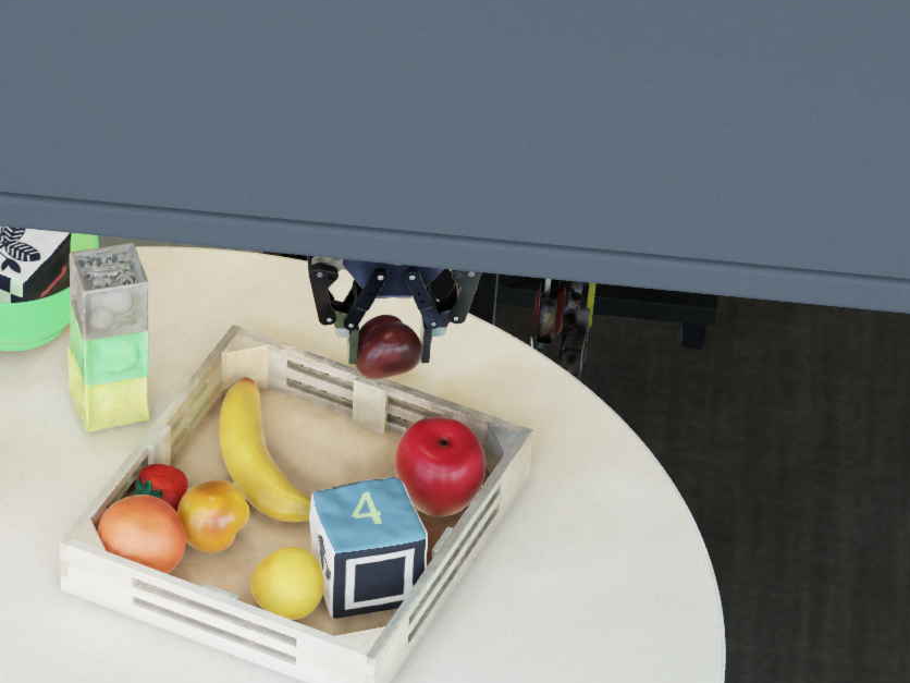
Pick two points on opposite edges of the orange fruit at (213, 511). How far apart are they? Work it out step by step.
Actual span ~ 5.6 cm
Edges: (204, 482), (225, 549)
Span in pixels = sqrt((225 - 204)**2 + (549 - 482)**2) = 70 px
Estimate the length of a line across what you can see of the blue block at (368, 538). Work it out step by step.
Actual span ~ 10.5 cm
Edges: (359, 481), (380, 611)
Span in pixels = sqrt((380 - 359)**2 + (611 - 481)**2) = 132 px
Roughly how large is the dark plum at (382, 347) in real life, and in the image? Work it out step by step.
Actual span ~ 5.2 cm
Edges: (358, 347), (422, 347)
Span in pixels = 422 - 358 = 64 px
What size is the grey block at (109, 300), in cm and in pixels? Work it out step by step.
Actual span ~ 7.4 cm
Edges: (102, 247), (115, 335)
Span in pixels = sqrt((115 - 102)**2 + (335 - 247)**2) = 89 px
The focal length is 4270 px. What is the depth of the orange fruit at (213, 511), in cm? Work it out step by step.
Depth = focal length * actual span / span in pixels = 4270 * 5.6 / 70 = 341.6 cm
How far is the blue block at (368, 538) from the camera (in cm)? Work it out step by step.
Depth = focal length * actual span / span in pixels = 4270 * 10.5 / 132 = 339.7 cm
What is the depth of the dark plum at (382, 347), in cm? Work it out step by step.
Depth = focal length * actual span / span in pixels = 4270 * 5.2 / 64 = 346.9 cm
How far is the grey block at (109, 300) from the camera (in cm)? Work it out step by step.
Depth = focal length * actual span / span in pixels = 4270 * 7.4 / 89 = 355.0 cm
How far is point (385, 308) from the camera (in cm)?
372.8
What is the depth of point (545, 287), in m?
3.867
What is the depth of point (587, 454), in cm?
360.1
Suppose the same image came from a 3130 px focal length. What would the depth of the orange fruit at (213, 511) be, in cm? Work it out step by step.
Depth = focal length * actual span / span in pixels = 3130 * 5.6 / 70 = 250.4 cm
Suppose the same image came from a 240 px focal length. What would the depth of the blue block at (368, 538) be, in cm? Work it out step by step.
Depth = focal length * actual span / span in pixels = 240 * 10.5 / 132 = 19.1 cm
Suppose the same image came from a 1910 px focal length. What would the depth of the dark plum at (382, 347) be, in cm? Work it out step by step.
Depth = focal length * actual span / span in pixels = 1910 * 5.2 / 64 = 155.2 cm
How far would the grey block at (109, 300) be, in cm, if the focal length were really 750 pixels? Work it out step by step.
Depth = focal length * actual span / span in pixels = 750 * 7.4 / 89 = 62.4 cm
